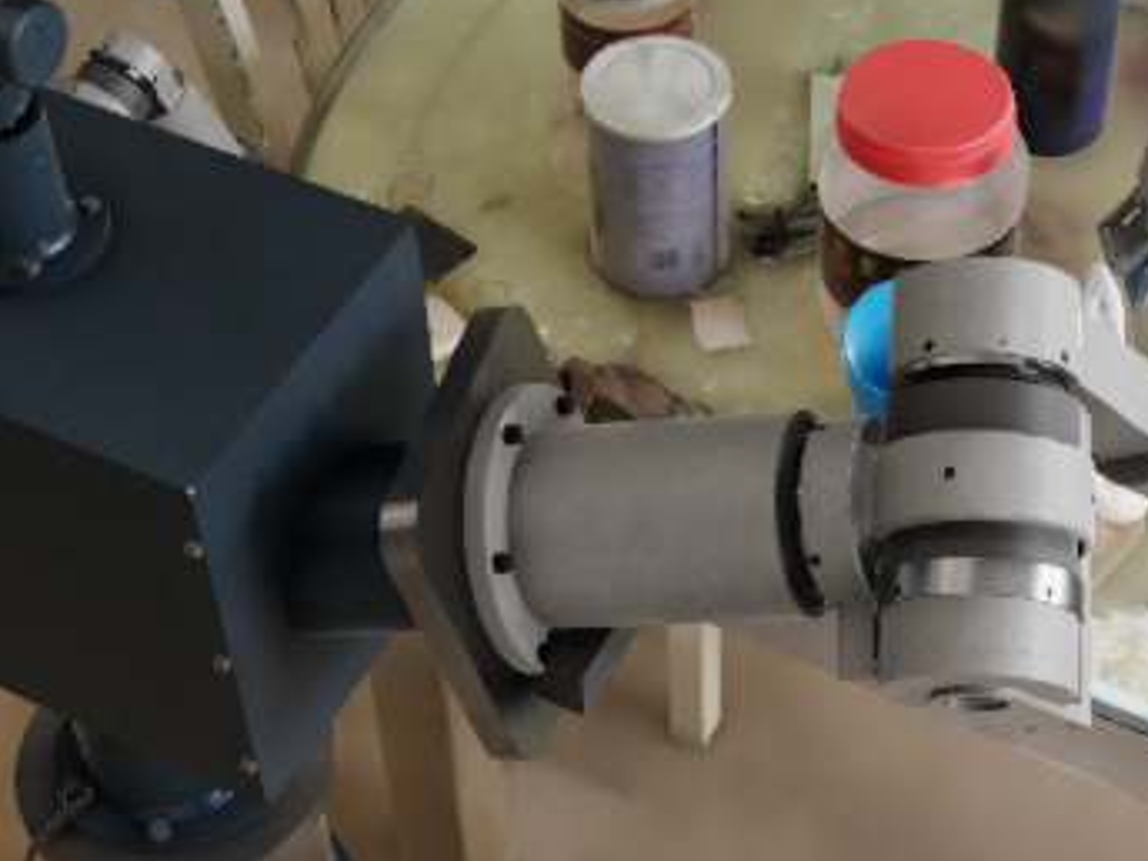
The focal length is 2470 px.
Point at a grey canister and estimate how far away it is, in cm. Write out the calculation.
Position in the image: (675, 238)
Endpoints: (590, 209), (726, 206)
Apparent span = sqrt((726 - 590)^2 + (209 - 206)^2) = 136 px
Physical span ≈ 9.6 cm
Distance from the camera = focal length * physical span / apparent span = 2470 * 9.6 / 136 = 174.4 cm
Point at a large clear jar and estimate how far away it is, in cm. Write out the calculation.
Position in the image: (902, 105)
Endpoints: (835, 113), (1014, 113)
Apparent span = 1014 - 835 = 179 px
Physical span ≈ 11.8 cm
Distance from the camera = focal length * physical span / apparent span = 2470 * 11.8 / 179 = 162.8 cm
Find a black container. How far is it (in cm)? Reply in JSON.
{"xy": [1059, 118], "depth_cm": 185.7}
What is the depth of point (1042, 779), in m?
2.418
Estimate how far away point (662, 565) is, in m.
0.947
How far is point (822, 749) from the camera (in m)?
2.440
